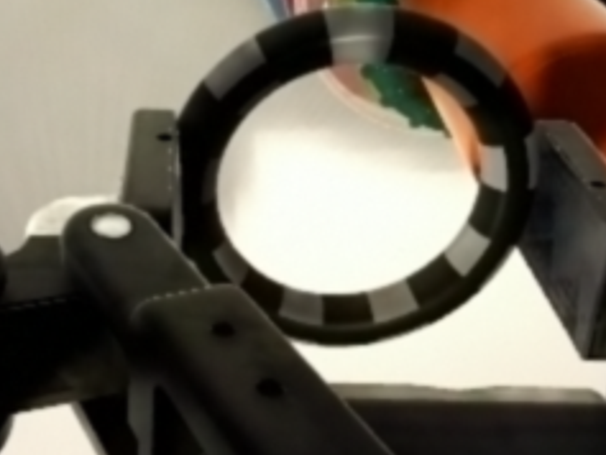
Q: Estimate the real-world distance between the point at (16, 379) and the point at (433, 75).
A: ~7.5 centimetres.
Q: Estimate the real-world distance between the point at (405, 218) and the point at (586, 428).
A: ~31.7 centimetres.
Q: Estimate the real-world distance between the point at (218, 295) and the point at (42, 152).
A: ~30.1 centimetres.
Q: Tell me the distance from the camera to the point at (369, 420).
A: ~9.7 centimetres.
Q: Identify the one closer to the camera: the point at (433, 75) or the point at (42, 152).
A: The point at (433, 75).
Q: What's the camera's distance to the point at (218, 295)?
A: ~10.0 centimetres.
